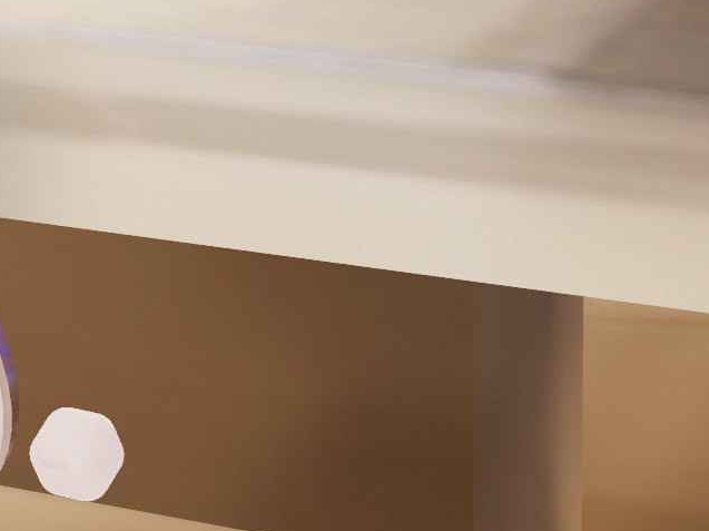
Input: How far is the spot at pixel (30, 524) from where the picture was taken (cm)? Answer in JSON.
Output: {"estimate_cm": 46.6}
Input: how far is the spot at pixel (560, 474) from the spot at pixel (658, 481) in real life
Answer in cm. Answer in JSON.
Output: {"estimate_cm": 9.2}
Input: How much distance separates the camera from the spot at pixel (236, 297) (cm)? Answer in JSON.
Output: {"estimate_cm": 50.9}
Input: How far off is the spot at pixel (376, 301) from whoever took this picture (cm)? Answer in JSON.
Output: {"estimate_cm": 50.1}
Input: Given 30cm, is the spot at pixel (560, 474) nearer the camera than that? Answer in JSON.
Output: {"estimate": false}
